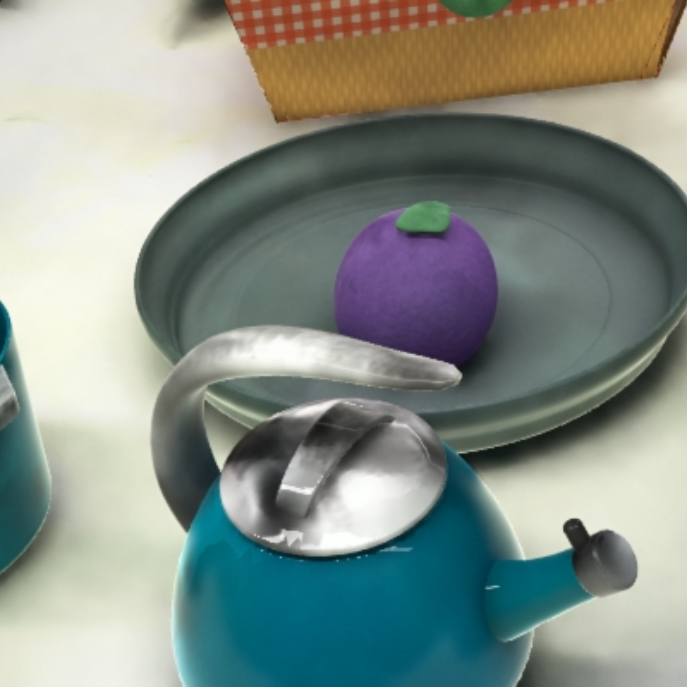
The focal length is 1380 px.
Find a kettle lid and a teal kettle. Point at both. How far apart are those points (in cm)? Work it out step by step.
Kettle lid: at (313, 481), depth ≈ 41.0 cm
Teal kettle: at (402, 593), depth ≈ 40.6 cm
Gap across the image ≈ 4.2 cm
Depth gap = 41.0 - 40.6 = 0.4 cm
Straight-line distance = √(gap across the image² + depth gap²) = √(4.2² + 0.4²) = 4.2 cm
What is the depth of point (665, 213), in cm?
63.9
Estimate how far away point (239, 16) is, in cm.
74.3
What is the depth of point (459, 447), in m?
0.535
